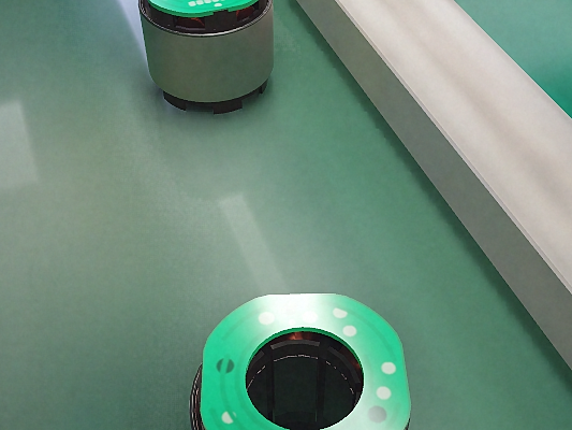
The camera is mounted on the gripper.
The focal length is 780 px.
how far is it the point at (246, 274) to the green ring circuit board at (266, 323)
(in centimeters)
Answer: Approximately 6.6 cm
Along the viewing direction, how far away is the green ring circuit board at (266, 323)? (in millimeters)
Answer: Approximately 162 mm
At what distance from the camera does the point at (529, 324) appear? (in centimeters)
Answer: Approximately 21.4 cm
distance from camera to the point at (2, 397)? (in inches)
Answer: Approximately 7.9 in
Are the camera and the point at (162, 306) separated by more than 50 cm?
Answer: Nope
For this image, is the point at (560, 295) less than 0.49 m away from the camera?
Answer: Yep
